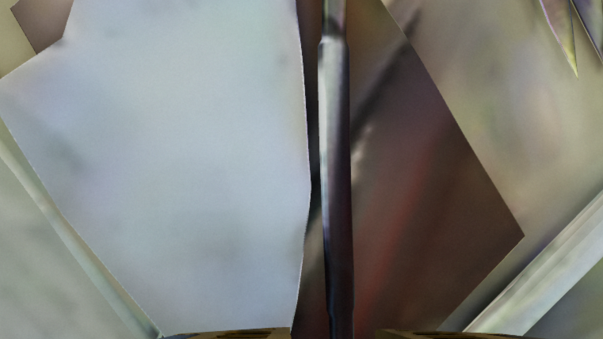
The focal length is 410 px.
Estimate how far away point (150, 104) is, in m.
0.127
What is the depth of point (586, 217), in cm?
14.2
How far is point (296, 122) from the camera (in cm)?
13.3
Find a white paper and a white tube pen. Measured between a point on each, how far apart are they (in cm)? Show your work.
White paper: pixel (164, 74), depth ≈ 12.7 cm
White tube pen: pixel (585, 231), depth ≈ 14.1 cm
Gap in the image plane ≈ 14.9 cm
Depth gap = 14.1 − 12.7 = 1.4 cm
Straight-line distance = √(gap in the image plane² + depth gap²) = √(14.9² + 1.4²) = 15.0 cm
